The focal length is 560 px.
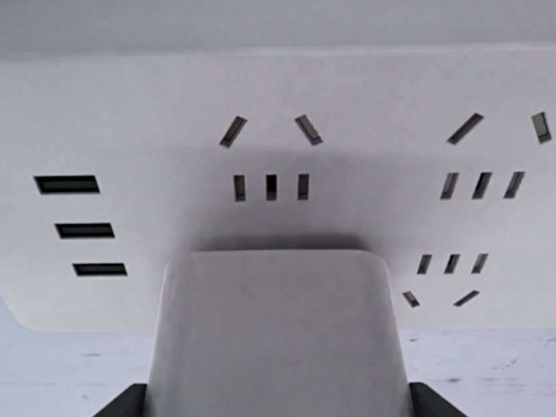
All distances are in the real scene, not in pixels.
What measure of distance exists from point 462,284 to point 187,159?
0.246 feet

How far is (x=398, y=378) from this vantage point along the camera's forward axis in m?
0.097

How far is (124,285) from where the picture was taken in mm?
135

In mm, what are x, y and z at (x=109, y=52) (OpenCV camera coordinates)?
(-27, -25, 90)

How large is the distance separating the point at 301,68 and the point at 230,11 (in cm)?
1.8

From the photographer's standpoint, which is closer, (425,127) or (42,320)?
(425,127)

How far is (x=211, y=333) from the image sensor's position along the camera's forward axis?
10.2 cm

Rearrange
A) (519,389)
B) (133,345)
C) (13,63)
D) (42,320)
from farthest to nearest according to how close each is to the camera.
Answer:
(519,389) > (133,345) > (42,320) > (13,63)

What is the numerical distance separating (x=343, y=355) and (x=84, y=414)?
0.196m

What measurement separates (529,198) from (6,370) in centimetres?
20.4

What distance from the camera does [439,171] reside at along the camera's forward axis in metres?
0.110

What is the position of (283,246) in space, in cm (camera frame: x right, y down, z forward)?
(0.1, 0.9, 12.6)

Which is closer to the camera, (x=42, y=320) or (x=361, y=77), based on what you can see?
(x=361, y=77)

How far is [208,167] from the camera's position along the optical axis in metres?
0.108

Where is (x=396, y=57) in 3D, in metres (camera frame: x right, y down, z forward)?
(0.019, -0.024, 0.092)

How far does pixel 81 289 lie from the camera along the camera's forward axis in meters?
0.136

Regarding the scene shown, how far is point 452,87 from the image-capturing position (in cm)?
9.6

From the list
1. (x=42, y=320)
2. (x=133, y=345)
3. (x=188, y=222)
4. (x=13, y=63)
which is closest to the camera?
(x=13, y=63)

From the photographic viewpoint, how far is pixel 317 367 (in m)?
0.097

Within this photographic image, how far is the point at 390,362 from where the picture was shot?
9.9 cm

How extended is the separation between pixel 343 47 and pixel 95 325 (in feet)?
0.331
